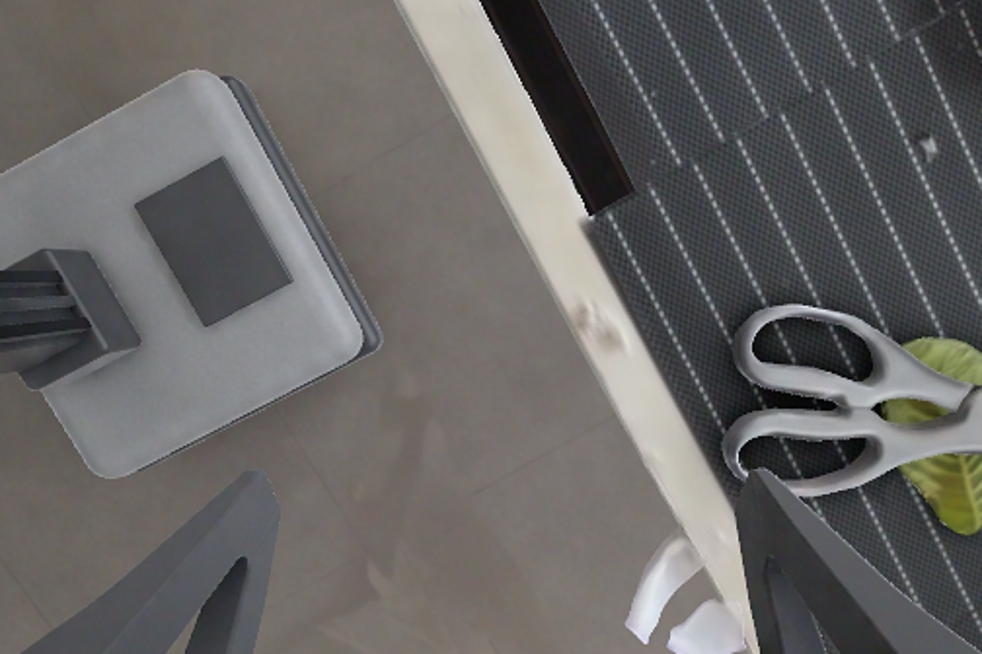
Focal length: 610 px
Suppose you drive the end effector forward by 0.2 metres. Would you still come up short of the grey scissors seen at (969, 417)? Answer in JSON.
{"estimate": false}
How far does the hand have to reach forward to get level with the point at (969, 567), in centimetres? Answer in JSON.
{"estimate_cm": 7.3}
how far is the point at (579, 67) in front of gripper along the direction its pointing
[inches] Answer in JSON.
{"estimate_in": 7.4}
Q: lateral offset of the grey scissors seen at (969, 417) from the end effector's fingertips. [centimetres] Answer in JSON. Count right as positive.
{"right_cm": 18.4}
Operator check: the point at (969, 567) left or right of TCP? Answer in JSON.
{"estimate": "right"}
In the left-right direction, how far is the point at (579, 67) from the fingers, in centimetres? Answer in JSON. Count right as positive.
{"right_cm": 2.7}
